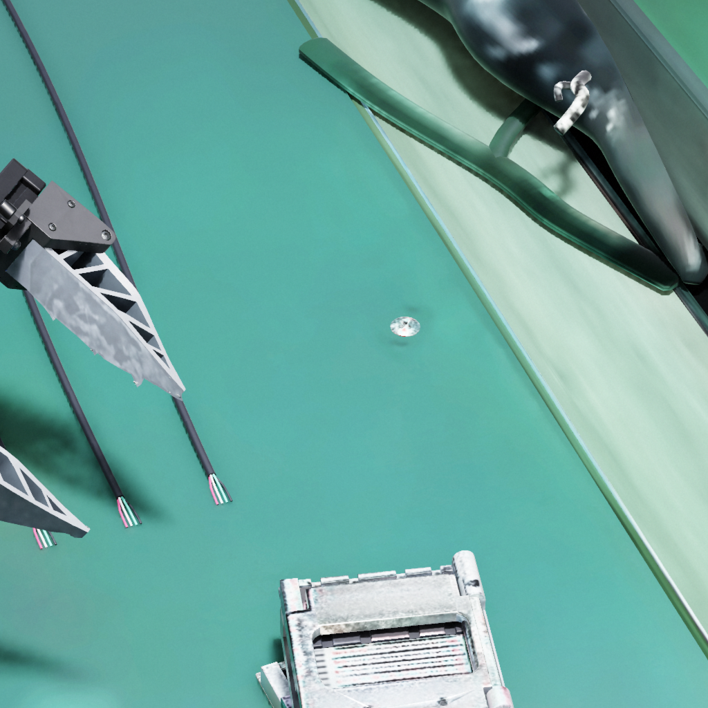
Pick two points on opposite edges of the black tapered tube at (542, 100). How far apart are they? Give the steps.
True span ≈ 9.0 cm
Opposite edges: (490, 180), (594, 24)
Span in the image = √((594 − 490)² + (180 − 24)²) = 187 px
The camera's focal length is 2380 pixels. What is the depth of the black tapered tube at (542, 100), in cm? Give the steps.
Distance from the camera = focal length × true span / span in the image = 2380 × 9.0 / 187 = 114.5 cm
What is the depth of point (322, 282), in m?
1.103
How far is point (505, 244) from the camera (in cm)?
113.0
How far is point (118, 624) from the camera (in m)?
0.942
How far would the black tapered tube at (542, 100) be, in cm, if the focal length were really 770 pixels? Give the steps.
Distance from the camera = focal length × true span / span in the image = 770 × 9.0 / 187 = 37.1 cm
